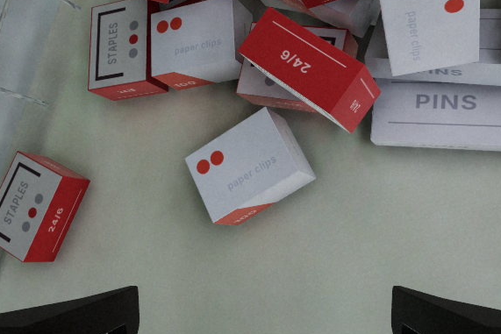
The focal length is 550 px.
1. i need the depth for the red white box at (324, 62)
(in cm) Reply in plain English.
The picture puts the red white box at (324, 62) at a depth of 22.4 centimetres.
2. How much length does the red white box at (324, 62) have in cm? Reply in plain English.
The object referred to as the red white box at (324, 62) is roughly 6.4 centimetres long.
